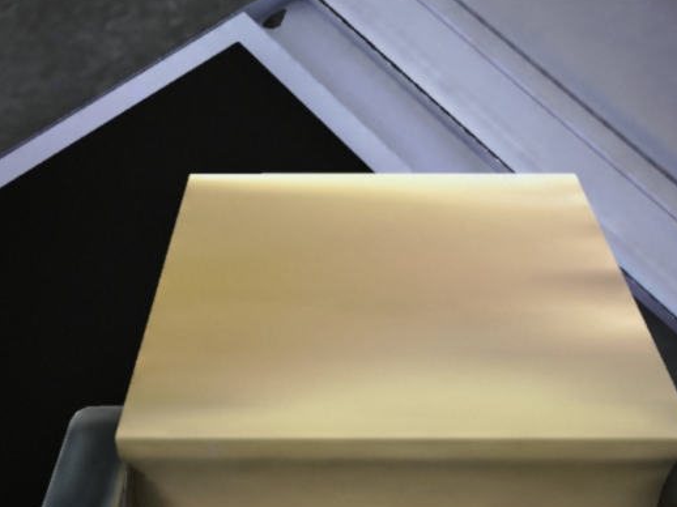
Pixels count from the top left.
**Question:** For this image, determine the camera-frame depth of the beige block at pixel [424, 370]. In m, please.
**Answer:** 0.09 m

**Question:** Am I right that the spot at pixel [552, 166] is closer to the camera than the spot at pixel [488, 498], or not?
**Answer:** no

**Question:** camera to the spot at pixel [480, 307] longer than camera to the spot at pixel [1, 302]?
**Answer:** no

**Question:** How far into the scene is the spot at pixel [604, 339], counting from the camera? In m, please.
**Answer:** 0.09 m

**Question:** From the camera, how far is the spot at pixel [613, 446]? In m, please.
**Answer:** 0.08 m

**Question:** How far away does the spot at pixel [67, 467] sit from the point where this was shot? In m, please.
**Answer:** 0.08 m

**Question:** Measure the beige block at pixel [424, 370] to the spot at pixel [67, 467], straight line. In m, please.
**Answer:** 0.03 m

